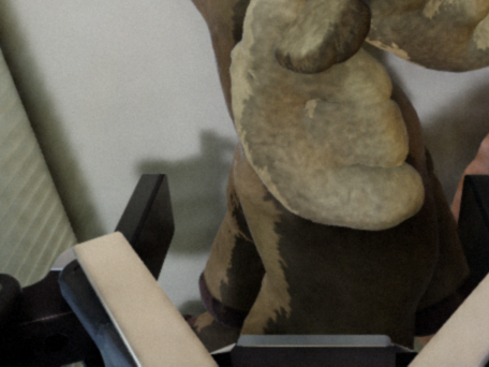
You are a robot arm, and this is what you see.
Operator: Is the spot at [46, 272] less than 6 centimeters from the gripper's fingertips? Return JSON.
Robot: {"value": false}
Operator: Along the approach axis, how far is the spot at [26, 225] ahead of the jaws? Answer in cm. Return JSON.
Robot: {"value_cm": 1.3}
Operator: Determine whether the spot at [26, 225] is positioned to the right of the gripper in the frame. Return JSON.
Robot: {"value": false}
